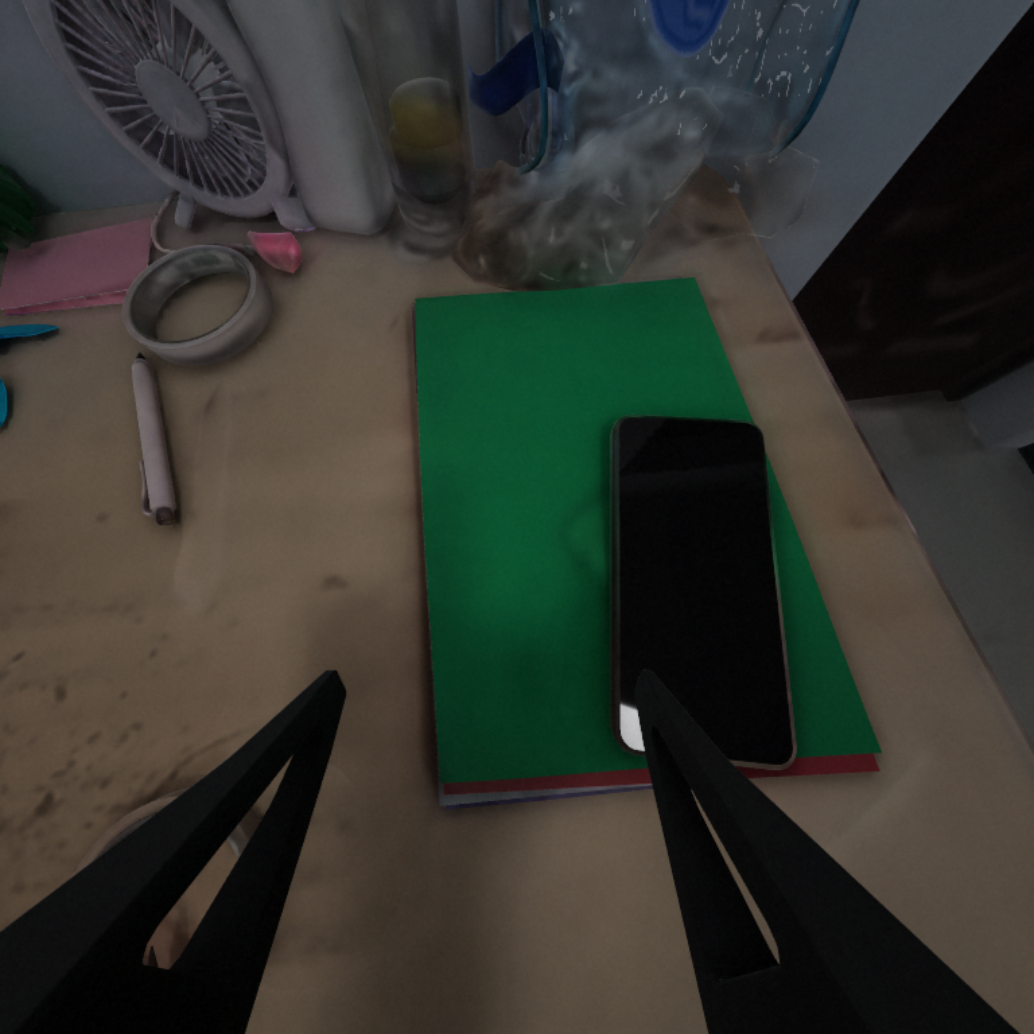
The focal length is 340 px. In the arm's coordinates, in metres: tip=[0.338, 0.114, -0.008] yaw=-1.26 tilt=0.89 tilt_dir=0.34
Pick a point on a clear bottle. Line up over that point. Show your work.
Clear bottle: at (424, 49)
Spot straight below the gripper: (502, 662)
Error right in the picture ~ -0.039 m
Error up in the picture ~ 0.308 m
Picture right, in the arm's axes = (cos(yaw), sin(yaw)) = (cos(-1.26), sin(-1.26)) = (0.306, -0.952)
Picture up, in the arm's axes = (-sin(yaw), cos(yaw)) = (0.952, 0.306)
Move = error right * picture right + error up * picture up = -0.039 * (0.306, -0.952) + 0.308 * (0.952, 0.306) = (0.281, 0.131) m
Goal = tip + move = (0.338, 0.114) + (0.281, 0.131) = (0.619, 0.245) m
Length of the move = sqrt(0.281**2 + 0.131**2) = 0.310 m
Lined up to begin with (within 0.02 m)? 0.310 >= 0.02, so no
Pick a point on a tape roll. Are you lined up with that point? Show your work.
Tape roll: at (140, 307)
Spot straight below the gripper: (502, 662)
Error right in the picture ~ -0.259 m
Error up in the picture ~ 0.232 m
Picture right, in the arm's axes = (cos(yaw), sin(yaw)) = (cos(-1.26), sin(-1.26)) = (0.306, -0.952)
Picture up, in the arm's axes = (-sin(yaw), cos(yaw)) = (0.952, 0.306)
Move = error right * picture right + error up * picture up = -0.259 * (0.306, -0.952) + 0.232 * (0.952, 0.306) = (0.142, 0.318) m
Goal = tip + move = (0.338, 0.114) + (0.142, 0.318) = (0.480, 0.432) m
Length of the move = sqrt(0.142**2 + 0.318**2) = 0.348 m
Lined up (within 0.02 m)? 0.348 >= 0.02, so no
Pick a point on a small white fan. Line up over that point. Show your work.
Small white fan: at (187, 105)
Spot straight below the gripper: (502, 662)
Error right in the picture ~ -0.201 m
Error up in the picture ~ 0.335 m
Picture right, in the arm's axes = (cos(yaw), sin(yaw)) = (cos(-1.26), sin(-1.26)) = (0.306, -0.952)
Picture up, in the arm's axes = (-sin(yaw), cos(yaw)) = (0.952, 0.306)
Move = error right * picture right + error up * picture up = -0.201 * (0.306, -0.952) + 0.335 * (0.952, 0.306) = (0.257, 0.294) m
Goal = tip + move = (0.338, 0.114) + (0.257, 0.294) = (0.595, 0.408) m
Length of the move = sqrt(0.257**2 + 0.294**2) = 0.390 m
Lined up to begin with (within 0.02 m)? 0.390 >= 0.02, so no
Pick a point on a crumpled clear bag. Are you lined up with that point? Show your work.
Crumpled clear bag: at (593, 249)
Spot straight below the gripper: (502, 662)
Error right in the picture ~ 0.059 m
Error up in the picture ~ 0.254 m
Picture right, in the arm's axes = (cos(yaw), sin(yaw)) = (cos(-1.26), sin(-1.26)) = (0.306, -0.952)
Picture up, in the arm's axes = (-sin(yaw), cos(yaw)) = (0.952, 0.306)
Move = error right * picture right + error up * picture up = 0.059 * (0.306, -0.952) + 0.254 * (0.952, 0.306) = (0.260, 0.022) m
Goal = tip + move = (0.338, 0.114) + (0.260, 0.022) = (0.598, 0.136) m
Length of the move = sqrt(0.260**2 + 0.022**2) = 0.261 m
Lined up (within 0.02 m)? 0.261 >= 0.02, so no
